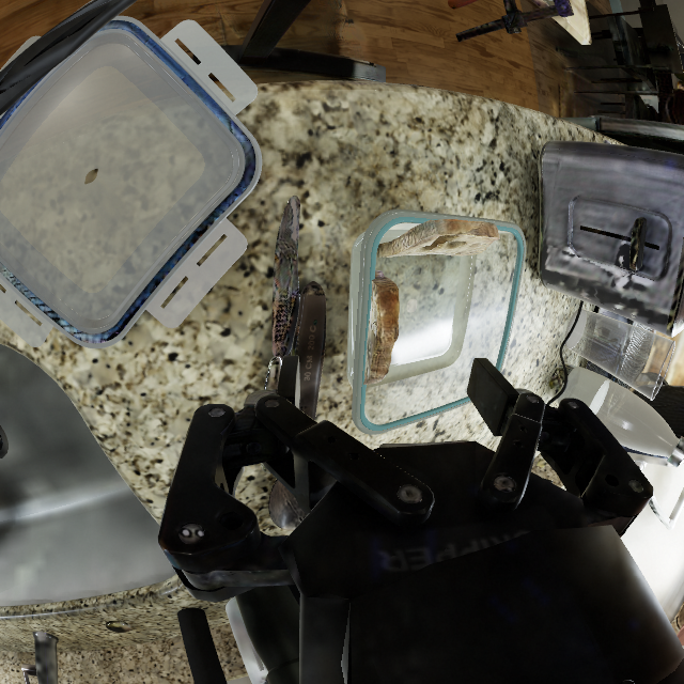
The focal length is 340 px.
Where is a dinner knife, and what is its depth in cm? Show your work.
Location: (283, 291)
Edges: (272, 292), (299, 294)
Apparent span = √((299 − 272)² + (294 − 292)²) = 27 px
Physical span ≈ 2.0 cm
Distance from the camera = focal length × physical span ÷ apparent span = 340 × 2.0 ÷ 27 = 25.2 cm
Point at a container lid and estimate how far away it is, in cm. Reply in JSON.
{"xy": [94, 254], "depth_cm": 16.5}
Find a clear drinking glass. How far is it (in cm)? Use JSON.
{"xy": [623, 343], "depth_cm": 36.8}
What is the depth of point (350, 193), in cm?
23.0
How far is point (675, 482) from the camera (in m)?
0.441
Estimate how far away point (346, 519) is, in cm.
7.1
